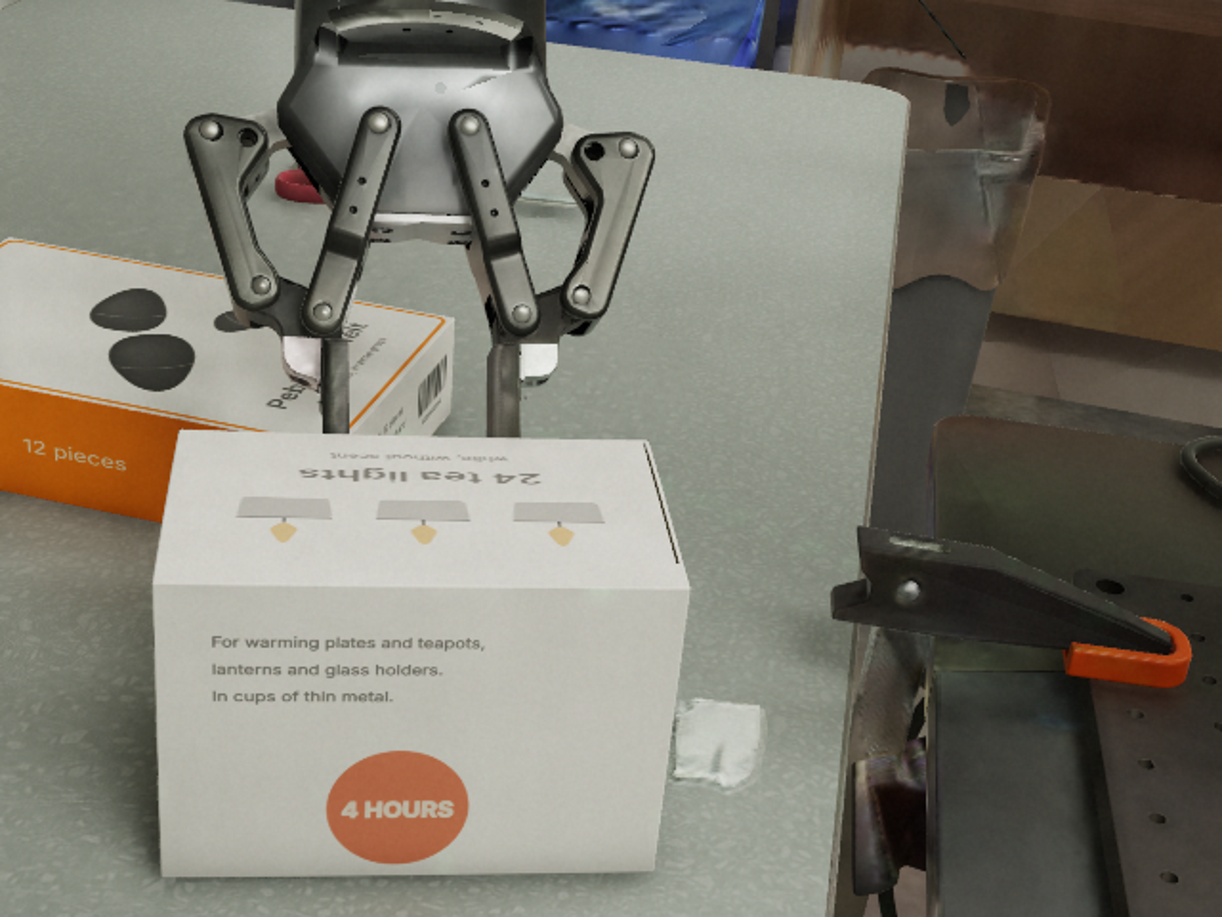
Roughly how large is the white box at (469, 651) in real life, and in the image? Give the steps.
Actual size ≈ 13.0 cm
Edges: (154, 654), (681, 649)
Size in the image = sqrt((681 - 154)^2 + (654 - 649)^2) = 527 px
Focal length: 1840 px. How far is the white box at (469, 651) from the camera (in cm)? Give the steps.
Depth = focal length * actual size / size in the image = 1840 * 13.0 / 527 = 45.4 cm
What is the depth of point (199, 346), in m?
0.68
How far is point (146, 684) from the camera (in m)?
0.56
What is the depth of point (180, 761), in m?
0.46
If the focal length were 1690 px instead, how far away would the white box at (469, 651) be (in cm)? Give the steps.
Depth = focal length * actual size / size in the image = 1690 * 13.0 / 527 = 41.7 cm
